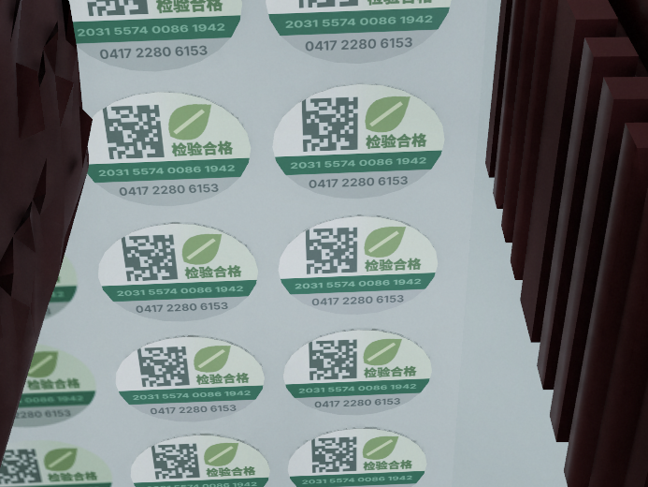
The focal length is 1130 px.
Say the depth of the surface at 340,318. Measure in mm.
Answer:
171
Say the depth of the oval green sticker at pixel 179,162. Measure in mm.
Answer:
154
Say the depth of the surface at 247,345. Measure in mm.
Answer:
173
